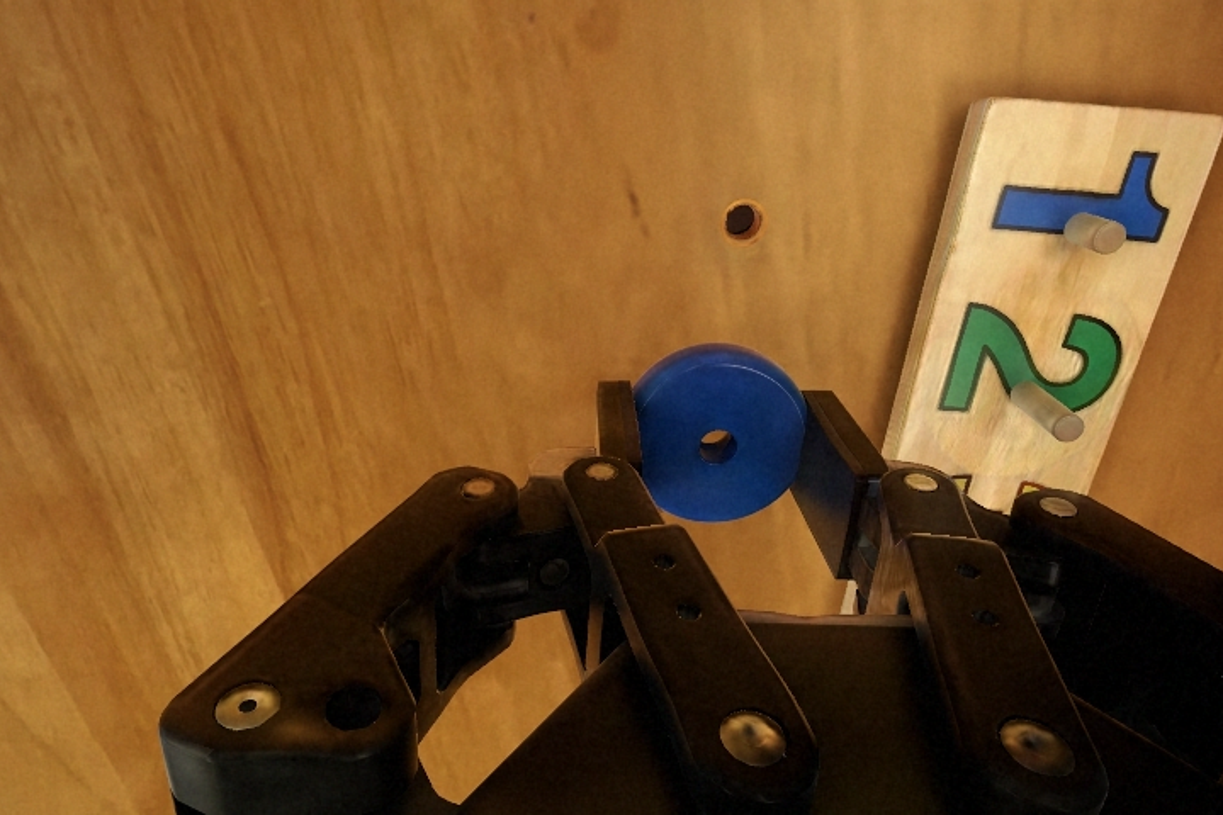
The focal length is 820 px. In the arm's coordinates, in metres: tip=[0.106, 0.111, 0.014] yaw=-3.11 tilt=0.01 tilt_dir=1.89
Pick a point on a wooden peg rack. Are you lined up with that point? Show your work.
Wooden peg rack: at (1008, 281)
Going straight down, the gripper lands at: (684, 356)
Error right in the picture ≈ 0.072 m
Error up in the picture ≈ 0.027 m
Picture right, in the arm's axes = (cos(yaw), sin(yaw)) = (cos(-3.11), sin(-3.11)) = (-1.000, -0.032)
Picture up, in the arm's axes = (-sin(yaw), cos(yaw)) = (0.032, -1.000)
Move = error right × picture right + error up × picture up = 0.072 × (-1.000, -0.032) + 0.027 × (0.032, -1.000) = (-0.071, -0.029) m
Goal = tip + move = (0.106, 0.111) + (-0.071, -0.029) = (0.035, 0.082) m
Distance to move = √((-0.071)² + (-0.029)²) = 0.077 m
Lined up (within 0.02 m)? 0.077 ≥ 0.02, so no
